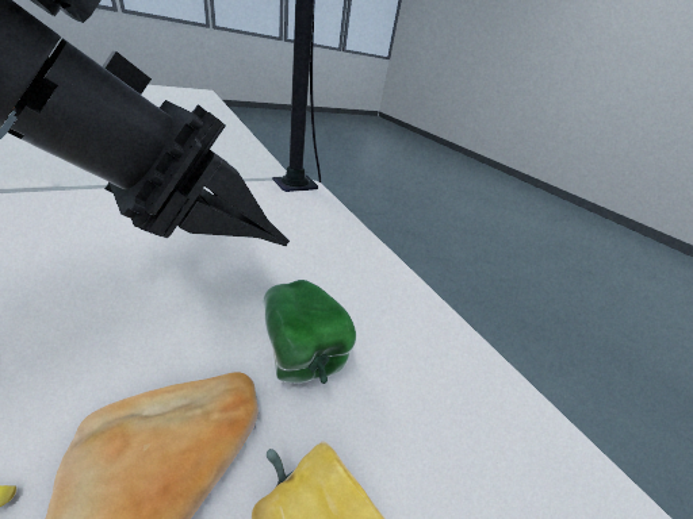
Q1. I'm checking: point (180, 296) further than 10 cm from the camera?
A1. Yes.

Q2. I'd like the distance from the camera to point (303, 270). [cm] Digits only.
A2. 37.6

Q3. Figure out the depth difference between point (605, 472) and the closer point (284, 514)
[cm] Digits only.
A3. 9.4

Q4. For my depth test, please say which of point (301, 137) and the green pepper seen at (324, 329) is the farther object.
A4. point (301, 137)

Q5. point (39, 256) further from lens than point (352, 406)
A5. Yes.

